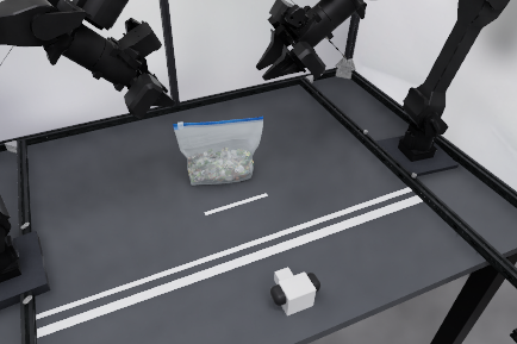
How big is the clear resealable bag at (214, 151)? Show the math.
Actual span ≈ 16.1 cm
Edges: (183, 153), (255, 149)
Span in the image = √((255 − 183)² + (153 − 149)²) = 72 px
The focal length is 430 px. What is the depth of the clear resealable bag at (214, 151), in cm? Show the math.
Depth = focal length × actual span ÷ span in the image = 430 × 16.1 ÷ 72 = 96.2 cm
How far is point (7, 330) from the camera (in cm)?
72.0
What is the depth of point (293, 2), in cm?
116.2
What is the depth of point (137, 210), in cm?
93.1
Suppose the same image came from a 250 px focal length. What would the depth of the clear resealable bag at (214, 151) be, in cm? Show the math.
Depth = focal length × actual span ÷ span in the image = 250 × 16.1 ÷ 72 = 55.9 cm
